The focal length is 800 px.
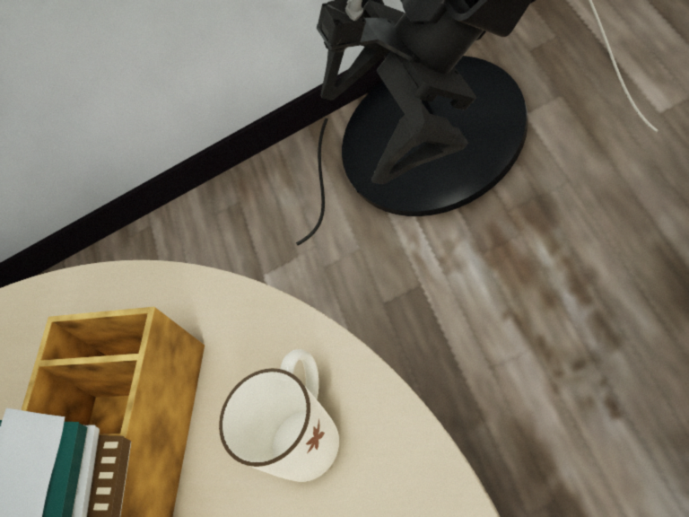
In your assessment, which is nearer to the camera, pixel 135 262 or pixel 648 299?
pixel 135 262

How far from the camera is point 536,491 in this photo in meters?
1.325

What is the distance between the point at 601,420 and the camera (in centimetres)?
134.1

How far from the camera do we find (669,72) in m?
1.618

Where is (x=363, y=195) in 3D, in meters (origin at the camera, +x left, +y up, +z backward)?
(-0.042, 0.137, -1.732)

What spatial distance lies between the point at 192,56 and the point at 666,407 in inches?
44.98

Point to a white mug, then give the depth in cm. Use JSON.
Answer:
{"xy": [271, 409], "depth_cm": 68.2}

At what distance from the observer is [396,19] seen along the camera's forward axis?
25.65 inches

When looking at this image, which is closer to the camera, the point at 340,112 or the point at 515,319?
the point at 515,319

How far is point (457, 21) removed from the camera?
0.596 metres

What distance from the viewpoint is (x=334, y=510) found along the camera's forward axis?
0.653 meters

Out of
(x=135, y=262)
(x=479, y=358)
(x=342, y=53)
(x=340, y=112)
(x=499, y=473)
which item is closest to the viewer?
(x=342, y=53)

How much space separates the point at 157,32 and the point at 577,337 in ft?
3.312

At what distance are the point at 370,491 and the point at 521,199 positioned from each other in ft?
3.468

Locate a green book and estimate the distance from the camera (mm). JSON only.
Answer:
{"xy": [63, 488], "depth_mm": 610}

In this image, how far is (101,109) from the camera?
67.69 inches

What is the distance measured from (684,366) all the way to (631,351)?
88 millimetres

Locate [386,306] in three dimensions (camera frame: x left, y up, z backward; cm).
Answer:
(-8.3, -9.6, -160.3)

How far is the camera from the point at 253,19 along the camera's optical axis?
5.461 feet
